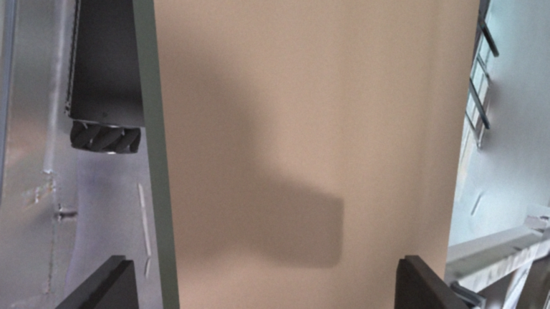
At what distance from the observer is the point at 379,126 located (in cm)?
11.8

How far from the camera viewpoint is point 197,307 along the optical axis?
8.1 centimetres

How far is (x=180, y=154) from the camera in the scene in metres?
0.07

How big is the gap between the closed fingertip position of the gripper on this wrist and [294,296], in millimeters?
13

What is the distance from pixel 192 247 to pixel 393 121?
0.294ft

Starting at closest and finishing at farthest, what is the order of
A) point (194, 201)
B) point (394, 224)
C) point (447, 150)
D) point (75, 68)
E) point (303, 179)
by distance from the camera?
point (194, 201)
point (303, 179)
point (394, 224)
point (447, 150)
point (75, 68)

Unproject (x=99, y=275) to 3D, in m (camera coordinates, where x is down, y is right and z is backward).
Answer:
(0.033, -0.048, -0.085)

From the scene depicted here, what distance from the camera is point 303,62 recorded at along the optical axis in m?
0.09

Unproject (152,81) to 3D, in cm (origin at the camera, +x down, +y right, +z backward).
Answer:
(-1.7, -2.8, -7.0)

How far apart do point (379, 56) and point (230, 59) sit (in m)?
0.06

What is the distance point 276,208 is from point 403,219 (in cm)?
7.8

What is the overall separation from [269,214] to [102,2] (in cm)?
69.2

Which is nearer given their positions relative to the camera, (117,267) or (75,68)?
(117,267)

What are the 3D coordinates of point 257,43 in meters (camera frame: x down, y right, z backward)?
(-0.028, -0.004, -0.078)

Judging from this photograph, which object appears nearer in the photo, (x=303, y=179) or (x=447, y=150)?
(x=303, y=179)

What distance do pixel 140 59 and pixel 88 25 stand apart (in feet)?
2.16

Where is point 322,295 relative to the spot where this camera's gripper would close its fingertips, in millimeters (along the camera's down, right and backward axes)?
(9, 21, -17)

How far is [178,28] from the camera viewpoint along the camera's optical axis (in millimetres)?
66

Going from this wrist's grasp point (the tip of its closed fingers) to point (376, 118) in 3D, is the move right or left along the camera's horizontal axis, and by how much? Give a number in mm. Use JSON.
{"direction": "right", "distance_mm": 41}

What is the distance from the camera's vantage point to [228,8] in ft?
0.24

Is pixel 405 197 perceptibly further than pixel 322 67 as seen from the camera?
Yes

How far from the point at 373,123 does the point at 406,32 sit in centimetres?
3.8

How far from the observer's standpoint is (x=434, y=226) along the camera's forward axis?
0.540 feet

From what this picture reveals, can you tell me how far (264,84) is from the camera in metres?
0.08

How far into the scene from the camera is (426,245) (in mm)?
163

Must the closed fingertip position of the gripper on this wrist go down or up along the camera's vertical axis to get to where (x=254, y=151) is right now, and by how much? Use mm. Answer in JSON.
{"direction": "up", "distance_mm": 44}

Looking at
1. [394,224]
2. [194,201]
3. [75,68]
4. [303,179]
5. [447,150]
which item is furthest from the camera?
[75,68]
